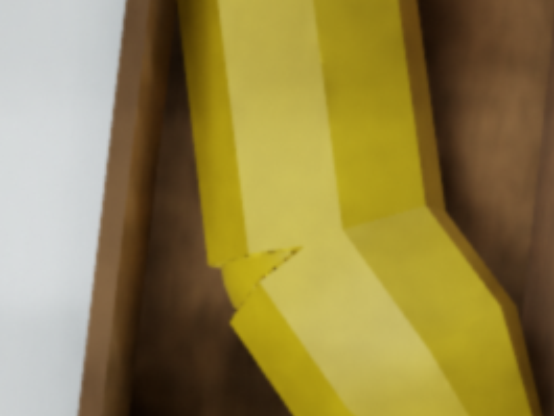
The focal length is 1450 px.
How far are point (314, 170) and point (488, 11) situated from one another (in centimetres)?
4.4

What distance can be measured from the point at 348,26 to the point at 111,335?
0.138 feet

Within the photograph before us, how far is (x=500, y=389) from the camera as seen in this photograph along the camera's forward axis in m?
0.15

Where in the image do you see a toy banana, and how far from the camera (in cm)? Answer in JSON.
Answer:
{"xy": [419, 352], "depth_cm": 15.1}

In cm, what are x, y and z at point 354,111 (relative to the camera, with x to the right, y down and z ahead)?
(0.8, -1.0, 15.7)

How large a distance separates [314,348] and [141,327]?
0.118 feet

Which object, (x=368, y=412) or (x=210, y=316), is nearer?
(x=368, y=412)

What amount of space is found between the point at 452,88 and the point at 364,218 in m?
0.04

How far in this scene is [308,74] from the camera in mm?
156

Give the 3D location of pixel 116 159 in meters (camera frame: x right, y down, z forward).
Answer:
(-0.017, -0.005, 0.153)

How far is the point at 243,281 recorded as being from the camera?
0.16 metres

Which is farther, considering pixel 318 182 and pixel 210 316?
pixel 210 316

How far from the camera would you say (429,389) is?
152 millimetres

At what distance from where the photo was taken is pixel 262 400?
0.18 meters

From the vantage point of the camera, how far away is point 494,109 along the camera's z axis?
0.19 metres

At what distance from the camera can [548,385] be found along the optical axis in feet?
0.55

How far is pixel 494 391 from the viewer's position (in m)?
0.15
